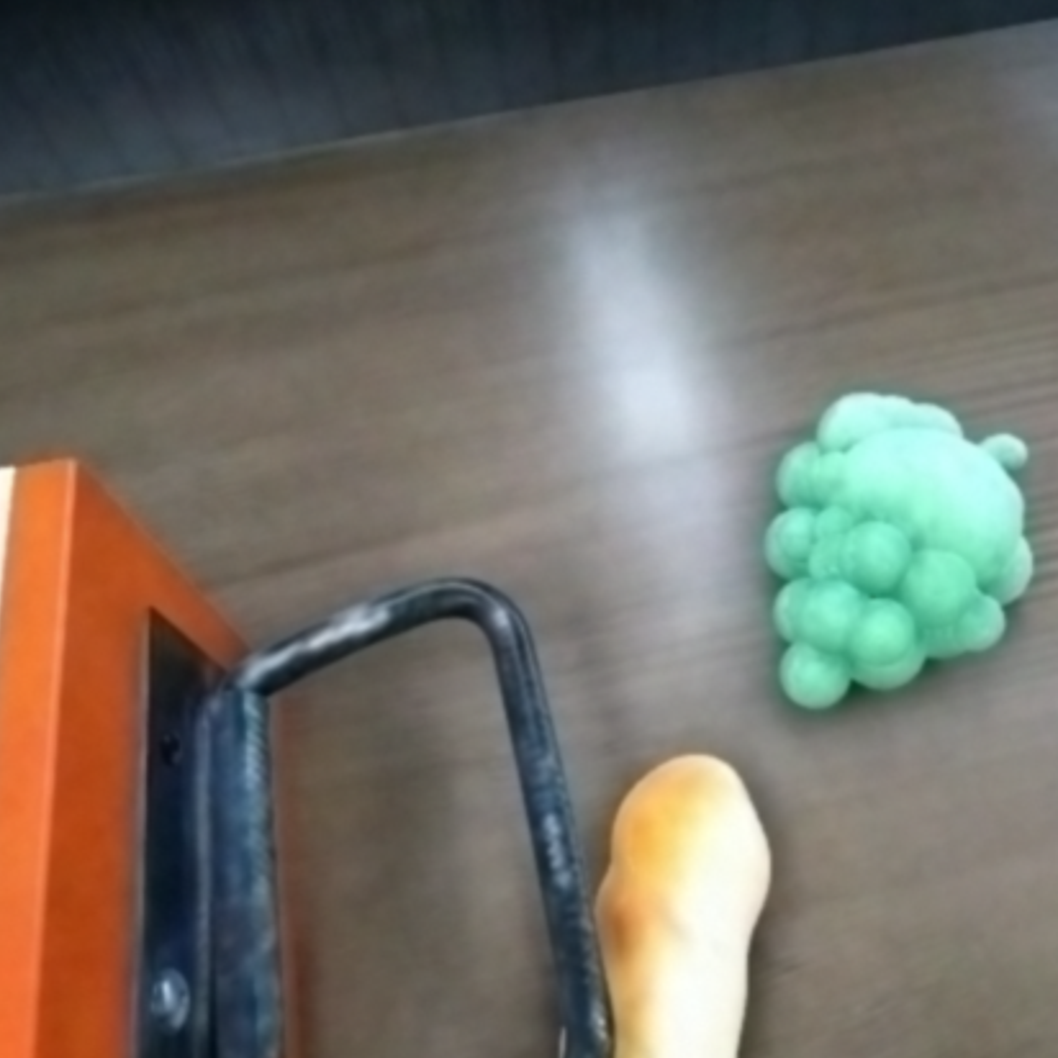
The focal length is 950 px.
How wide should I open the fingers to get around the green toy grapes? 5.7 cm
Using depth, how far is the green toy grapes near [902, 484] from the white drawer box near [165, 992]? 15.7 cm
Which sits closer to the camera, the green toy grapes or the white drawer box, in this frame? The white drawer box
